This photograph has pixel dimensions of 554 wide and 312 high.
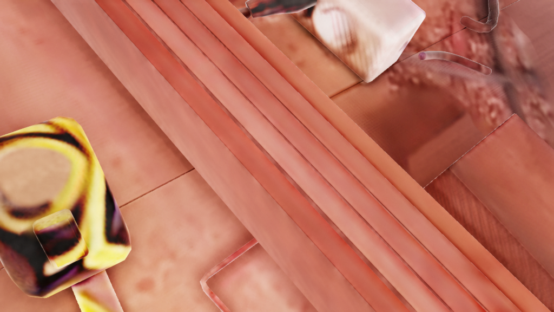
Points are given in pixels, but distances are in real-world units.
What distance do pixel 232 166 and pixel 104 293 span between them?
10.4cm

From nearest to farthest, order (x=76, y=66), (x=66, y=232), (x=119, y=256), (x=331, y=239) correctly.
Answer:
(x=331, y=239) → (x=66, y=232) → (x=119, y=256) → (x=76, y=66)

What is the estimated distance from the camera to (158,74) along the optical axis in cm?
20.1

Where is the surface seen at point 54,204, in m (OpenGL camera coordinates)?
(-0.097, -0.021, -0.201)

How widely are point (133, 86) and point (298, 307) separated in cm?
14.9

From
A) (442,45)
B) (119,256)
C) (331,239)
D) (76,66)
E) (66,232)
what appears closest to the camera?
(331,239)

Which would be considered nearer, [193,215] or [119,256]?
[119,256]

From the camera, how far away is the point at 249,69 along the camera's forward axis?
0.677 feet

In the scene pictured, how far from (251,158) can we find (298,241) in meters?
0.04

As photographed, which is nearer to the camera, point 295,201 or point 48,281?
point 295,201

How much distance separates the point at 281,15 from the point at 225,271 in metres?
0.20

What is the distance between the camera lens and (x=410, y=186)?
191mm

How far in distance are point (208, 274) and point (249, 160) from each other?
91 mm

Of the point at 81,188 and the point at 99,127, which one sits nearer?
the point at 81,188

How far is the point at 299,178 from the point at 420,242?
53 mm

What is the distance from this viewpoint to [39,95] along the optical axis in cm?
28.3

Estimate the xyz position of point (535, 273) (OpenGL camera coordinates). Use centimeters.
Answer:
(14.1, -6.4, -25.0)

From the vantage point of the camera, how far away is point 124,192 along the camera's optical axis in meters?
0.27

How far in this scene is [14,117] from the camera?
274 mm

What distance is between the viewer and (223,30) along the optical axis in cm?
21.5

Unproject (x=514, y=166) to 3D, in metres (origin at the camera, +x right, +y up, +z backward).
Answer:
(0.140, -0.006, -0.272)

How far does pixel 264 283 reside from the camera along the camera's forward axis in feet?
0.84

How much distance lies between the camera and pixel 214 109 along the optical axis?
193mm
